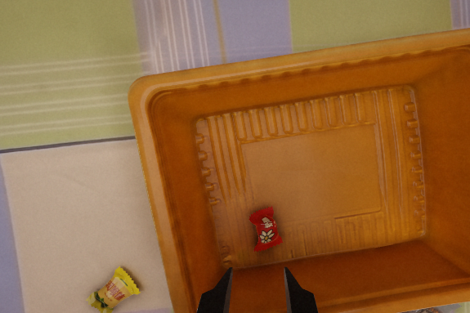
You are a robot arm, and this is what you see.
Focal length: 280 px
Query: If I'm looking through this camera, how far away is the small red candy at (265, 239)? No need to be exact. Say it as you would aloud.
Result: ten inches
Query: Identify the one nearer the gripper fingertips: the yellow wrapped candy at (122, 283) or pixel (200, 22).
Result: the yellow wrapped candy at (122, 283)
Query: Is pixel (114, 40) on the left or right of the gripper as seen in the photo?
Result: left
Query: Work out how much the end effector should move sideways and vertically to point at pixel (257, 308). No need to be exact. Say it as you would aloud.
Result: zero inches left, two inches down
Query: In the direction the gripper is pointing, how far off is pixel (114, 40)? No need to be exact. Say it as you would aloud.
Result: four inches
